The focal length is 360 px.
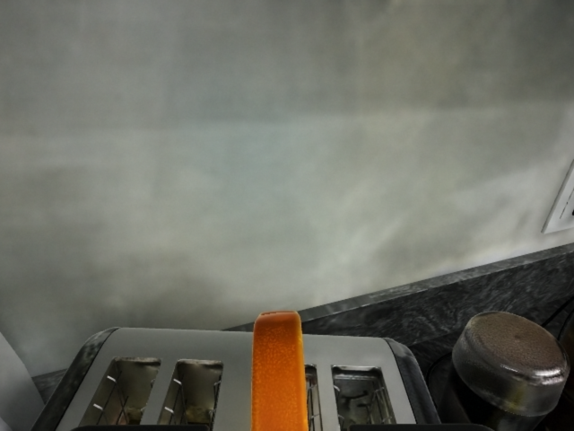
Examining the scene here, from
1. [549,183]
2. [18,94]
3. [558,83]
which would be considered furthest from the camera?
[549,183]

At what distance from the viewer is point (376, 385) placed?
279mm

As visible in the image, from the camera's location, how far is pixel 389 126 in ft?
1.171

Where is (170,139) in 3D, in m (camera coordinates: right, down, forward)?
(-0.092, -0.060, 0.282)

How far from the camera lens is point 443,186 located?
0.425 m

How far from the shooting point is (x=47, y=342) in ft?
1.057

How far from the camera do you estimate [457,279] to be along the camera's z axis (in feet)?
1.640

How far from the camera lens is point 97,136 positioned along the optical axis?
0.260 m

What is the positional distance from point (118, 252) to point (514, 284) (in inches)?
21.73

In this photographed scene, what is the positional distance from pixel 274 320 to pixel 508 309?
0.579m

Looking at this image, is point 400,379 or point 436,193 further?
point 436,193

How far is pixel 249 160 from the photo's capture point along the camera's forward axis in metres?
0.316

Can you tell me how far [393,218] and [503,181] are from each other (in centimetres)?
16.2

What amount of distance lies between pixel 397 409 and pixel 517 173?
36.0cm

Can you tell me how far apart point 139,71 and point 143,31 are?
0.026m

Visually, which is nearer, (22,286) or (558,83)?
(22,286)

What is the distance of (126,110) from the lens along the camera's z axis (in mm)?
260

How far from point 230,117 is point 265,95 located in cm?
3.3

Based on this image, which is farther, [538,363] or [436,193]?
[436,193]

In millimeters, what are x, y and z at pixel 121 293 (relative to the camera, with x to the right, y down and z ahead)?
(-154, 72, 328)

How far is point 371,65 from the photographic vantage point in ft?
1.049

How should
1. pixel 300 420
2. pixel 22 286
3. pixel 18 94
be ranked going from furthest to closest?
pixel 22 286
pixel 18 94
pixel 300 420

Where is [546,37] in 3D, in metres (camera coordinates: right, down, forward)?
(0.265, -0.182, 0.381)
